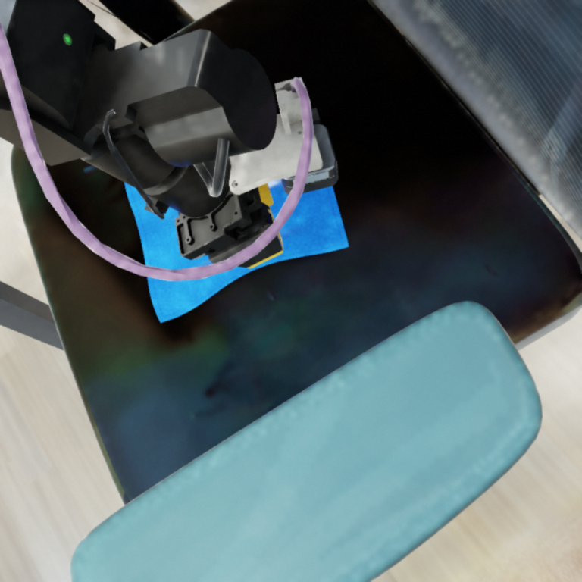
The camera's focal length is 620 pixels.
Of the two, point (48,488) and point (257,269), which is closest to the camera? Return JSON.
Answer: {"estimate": "point (257,269)"}
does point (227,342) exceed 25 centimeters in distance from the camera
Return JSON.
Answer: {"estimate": true}
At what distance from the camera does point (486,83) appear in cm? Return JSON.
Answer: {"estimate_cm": 47.6}
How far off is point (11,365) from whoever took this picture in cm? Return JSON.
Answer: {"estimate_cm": 125.6}
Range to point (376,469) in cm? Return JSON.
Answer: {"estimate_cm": 29.0}
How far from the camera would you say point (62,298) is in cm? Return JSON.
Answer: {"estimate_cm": 62.5}
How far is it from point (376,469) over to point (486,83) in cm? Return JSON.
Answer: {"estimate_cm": 32.6}
